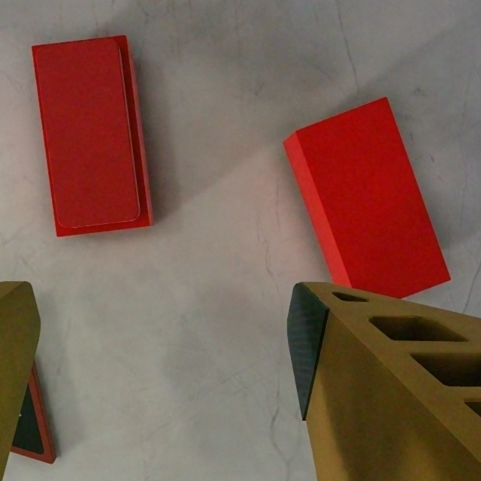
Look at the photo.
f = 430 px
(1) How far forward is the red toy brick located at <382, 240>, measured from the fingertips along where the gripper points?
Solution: 47 mm
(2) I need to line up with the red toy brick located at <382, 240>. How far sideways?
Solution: 68 mm to the right
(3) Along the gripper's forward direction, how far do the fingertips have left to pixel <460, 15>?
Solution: 111 mm
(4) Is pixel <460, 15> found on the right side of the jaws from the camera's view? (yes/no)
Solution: yes
